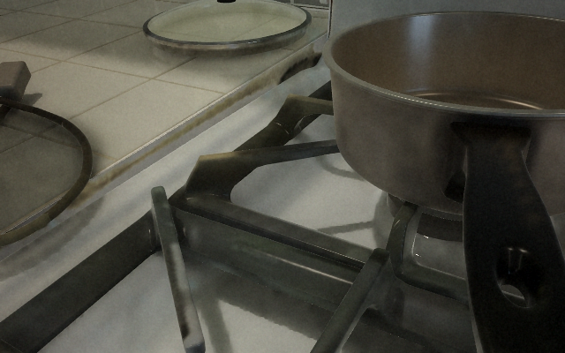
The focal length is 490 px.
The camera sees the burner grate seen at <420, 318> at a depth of 7.9 in.
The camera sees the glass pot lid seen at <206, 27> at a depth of 17.8 in.
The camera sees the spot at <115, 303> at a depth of 9.0 in.
